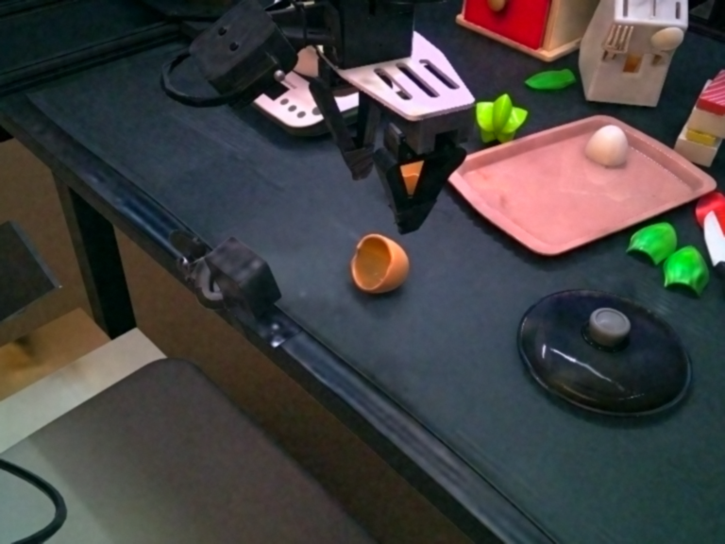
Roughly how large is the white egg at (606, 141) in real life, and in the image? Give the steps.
Physical size ≈ 3.7 cm
Edge pixels: (606, 125), (606, 165)
Apparent size = 165 - 125 = 40 px
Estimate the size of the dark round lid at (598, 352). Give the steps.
Physical size ≈ 11.8 cm
Edge pixels: (519, 326), (689, 383)
Apparent size = √((689 - 519)² + (383 - 326)²) = 179 px
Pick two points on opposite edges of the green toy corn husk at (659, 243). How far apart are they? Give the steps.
Physical size ≈ 3.3 cm
Edge pixels: (636, 233), (674, 250)
Apparent size = √((674 - 636)² + (250 - 233)²) = 42 px
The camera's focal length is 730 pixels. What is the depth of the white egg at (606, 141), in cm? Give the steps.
Distance = focal length × physical size / apparent size = 730 × 3.7 / 40 = 67.5 cm
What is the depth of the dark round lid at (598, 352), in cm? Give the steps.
Distance = focal length × physical size / apparent size = 730 × 11.8 / 179 = 48.1 cm
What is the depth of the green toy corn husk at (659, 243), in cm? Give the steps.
Distance = focal length × physical size / apparent size = 730 × 3.3 / 42 = 57.4 cm
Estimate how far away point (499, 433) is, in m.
0.47
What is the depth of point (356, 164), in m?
0.53
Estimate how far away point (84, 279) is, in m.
1.15
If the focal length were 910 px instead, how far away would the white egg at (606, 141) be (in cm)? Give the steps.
Distance = focal length × physical size / apparent size = 910 × 3.7 / 40 = 84.2 cm
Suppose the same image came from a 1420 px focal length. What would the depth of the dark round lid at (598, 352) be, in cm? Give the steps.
Distance = focal length × physical size / apparent size = 1420 × 11.8 / 179 = 93.6 cm
